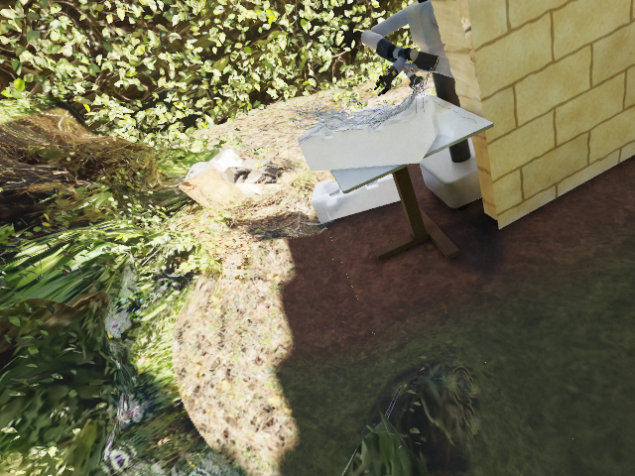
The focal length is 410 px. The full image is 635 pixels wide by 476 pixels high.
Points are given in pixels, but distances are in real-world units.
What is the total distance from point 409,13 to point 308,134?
0.935 metres

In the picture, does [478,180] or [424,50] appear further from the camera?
[478,180]

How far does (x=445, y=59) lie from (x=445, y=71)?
2.50 inches

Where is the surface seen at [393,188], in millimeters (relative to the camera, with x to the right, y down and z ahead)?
(574, -372, 3107)

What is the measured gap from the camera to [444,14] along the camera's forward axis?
185.7 centimetres

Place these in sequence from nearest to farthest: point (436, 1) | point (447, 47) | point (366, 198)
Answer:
1. point (436, 1)
2. point (447, 47)
3. point (366, 198)

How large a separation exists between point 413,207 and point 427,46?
36.32 inches

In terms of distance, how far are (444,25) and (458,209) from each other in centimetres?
121.2

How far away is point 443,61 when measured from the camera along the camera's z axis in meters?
2.170

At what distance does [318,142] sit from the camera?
213.9cm

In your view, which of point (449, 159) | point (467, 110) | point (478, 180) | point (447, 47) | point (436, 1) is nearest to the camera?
point (436, 1)

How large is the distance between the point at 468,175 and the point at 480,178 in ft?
0.429

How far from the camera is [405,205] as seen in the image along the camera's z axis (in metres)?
2.516

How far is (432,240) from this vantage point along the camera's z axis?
104.02 inches

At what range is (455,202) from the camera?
2.698 metres

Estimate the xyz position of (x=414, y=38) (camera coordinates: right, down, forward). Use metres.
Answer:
(0.570, -1.177, 2.418)

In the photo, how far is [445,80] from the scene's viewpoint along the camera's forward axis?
245.9 cm

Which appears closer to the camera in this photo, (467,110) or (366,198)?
(467,110)

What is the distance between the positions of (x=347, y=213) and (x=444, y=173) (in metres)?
0.838

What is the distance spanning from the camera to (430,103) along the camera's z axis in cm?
195.7

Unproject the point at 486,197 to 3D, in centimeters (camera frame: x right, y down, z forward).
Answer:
(104.8, -24.9, 254.3)

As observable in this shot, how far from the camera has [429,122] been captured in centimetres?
196.1

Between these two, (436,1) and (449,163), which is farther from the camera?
(449,163)
